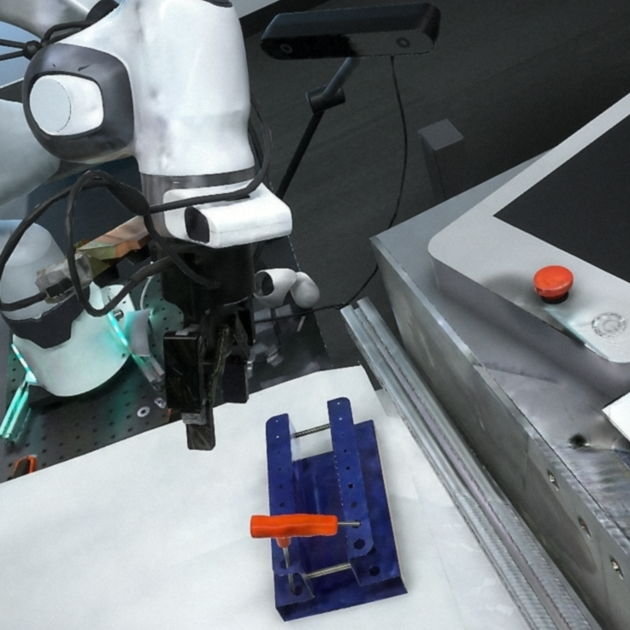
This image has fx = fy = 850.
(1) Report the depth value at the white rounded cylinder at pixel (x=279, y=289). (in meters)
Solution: 1.231 m
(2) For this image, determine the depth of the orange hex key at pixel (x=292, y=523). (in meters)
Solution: 0.710 m
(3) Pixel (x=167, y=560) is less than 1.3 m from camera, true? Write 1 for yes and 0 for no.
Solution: 1
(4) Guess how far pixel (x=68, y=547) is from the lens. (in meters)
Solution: 0.960 m
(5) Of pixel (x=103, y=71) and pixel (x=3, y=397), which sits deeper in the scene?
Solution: pixel (x=3, y=397)
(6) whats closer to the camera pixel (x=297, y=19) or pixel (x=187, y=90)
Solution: pixel (x=187, y=90)
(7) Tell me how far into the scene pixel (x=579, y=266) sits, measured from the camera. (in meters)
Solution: 0.695 m
